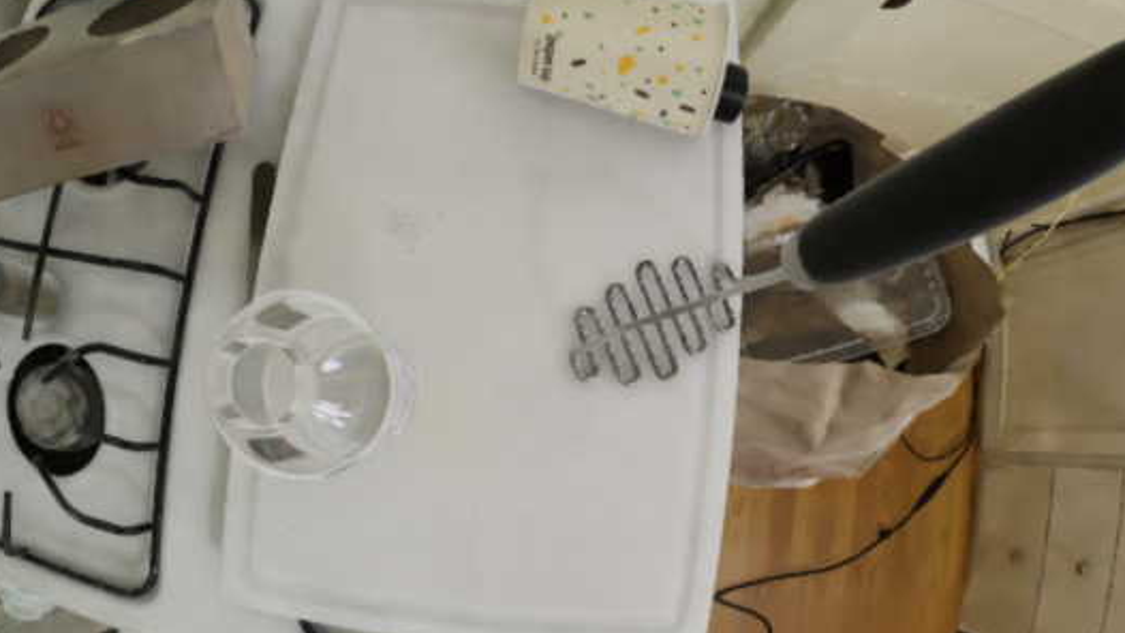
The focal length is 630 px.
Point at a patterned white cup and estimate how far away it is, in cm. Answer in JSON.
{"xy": [646, 39], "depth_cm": 32.1}
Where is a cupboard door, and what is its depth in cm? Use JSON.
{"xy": [1108, 298], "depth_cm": 89.1}
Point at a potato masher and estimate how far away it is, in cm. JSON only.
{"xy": [1066, 131], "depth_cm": 7.3}
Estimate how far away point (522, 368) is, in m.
0.346
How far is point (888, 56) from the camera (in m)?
0.822
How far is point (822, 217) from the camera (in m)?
0.158
